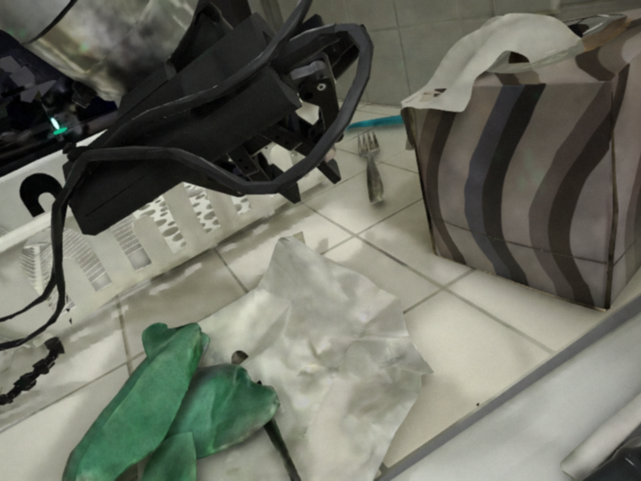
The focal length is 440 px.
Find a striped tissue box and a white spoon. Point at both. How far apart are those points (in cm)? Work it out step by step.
Striped tissue box: at (581, 210), depth ≈ 21.9 cm
White spoon: at (588, 453), depth ≈ 19.4 cm
Offset in the image plane ≈ 11.1 cm
Depth offset = 21.9 - 19.4 = 2.5 cm
Distance = √(offset in the image plane² + depth offset²) = √(11.1² + 2.5²) = 11.4 cm
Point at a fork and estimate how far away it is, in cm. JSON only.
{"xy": [378, 192], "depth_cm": 44.4}
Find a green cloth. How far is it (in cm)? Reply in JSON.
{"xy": [159, 383], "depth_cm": 23.4}
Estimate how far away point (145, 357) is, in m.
0.341
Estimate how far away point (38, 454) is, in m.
0.294
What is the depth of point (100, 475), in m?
0.202
